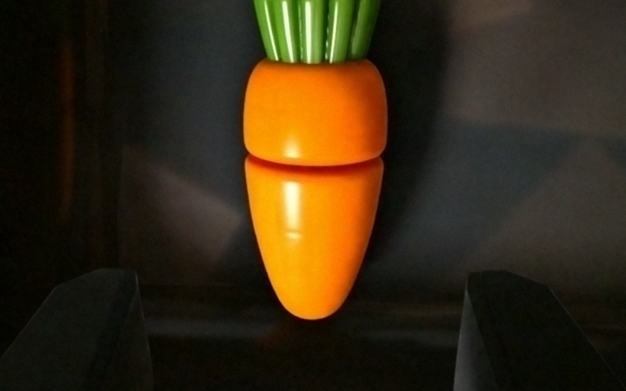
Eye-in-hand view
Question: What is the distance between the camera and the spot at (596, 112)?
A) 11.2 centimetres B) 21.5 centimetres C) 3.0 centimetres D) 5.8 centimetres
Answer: B

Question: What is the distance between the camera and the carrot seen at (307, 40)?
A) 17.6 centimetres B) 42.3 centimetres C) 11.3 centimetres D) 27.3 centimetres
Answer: A

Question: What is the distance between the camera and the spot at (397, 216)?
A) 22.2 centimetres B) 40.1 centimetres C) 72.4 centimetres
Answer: A

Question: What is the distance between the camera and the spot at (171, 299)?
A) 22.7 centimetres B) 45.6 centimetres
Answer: A

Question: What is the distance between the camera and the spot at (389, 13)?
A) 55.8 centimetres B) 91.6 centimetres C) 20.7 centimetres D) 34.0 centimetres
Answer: C

